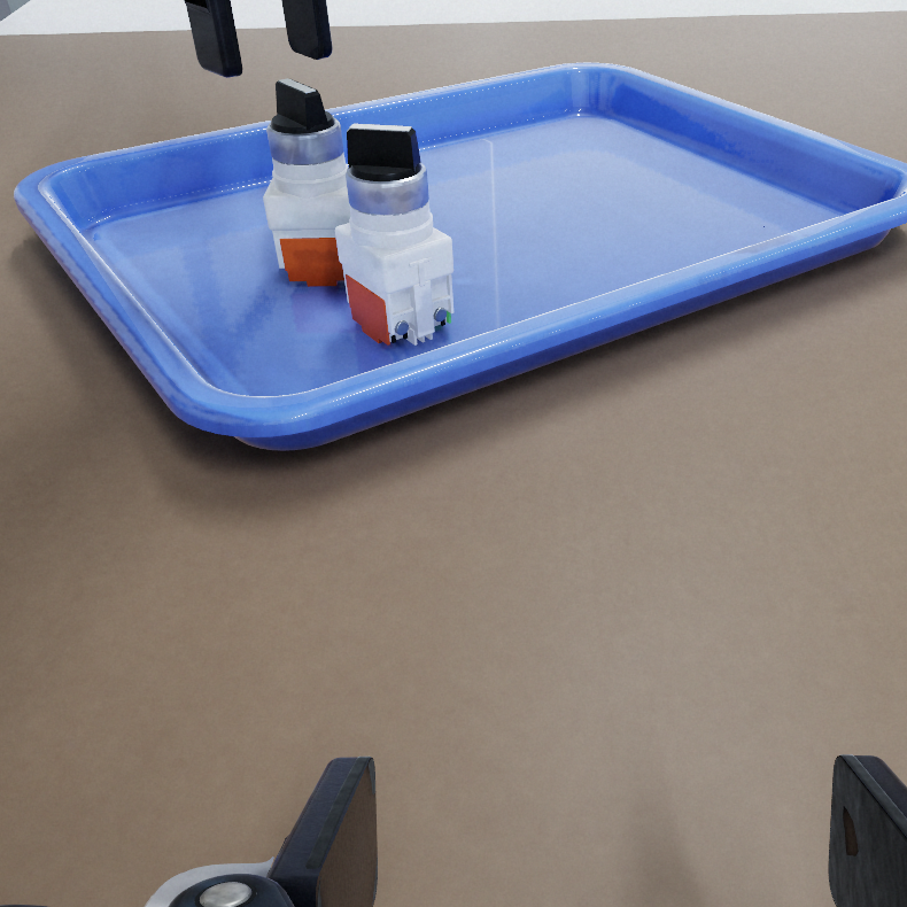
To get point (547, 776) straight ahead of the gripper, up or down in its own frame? down
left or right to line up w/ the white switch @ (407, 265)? left
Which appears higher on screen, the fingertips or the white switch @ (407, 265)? the white switch @ (407, 265)
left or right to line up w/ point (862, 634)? right
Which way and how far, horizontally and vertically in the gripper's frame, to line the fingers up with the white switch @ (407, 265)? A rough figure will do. left 6 centimetres / up 10 centimetres
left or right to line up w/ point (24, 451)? left
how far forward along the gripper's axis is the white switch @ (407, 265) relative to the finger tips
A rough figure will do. around 21 centimetres
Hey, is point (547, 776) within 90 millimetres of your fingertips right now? yes
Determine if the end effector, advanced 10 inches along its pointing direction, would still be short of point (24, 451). no
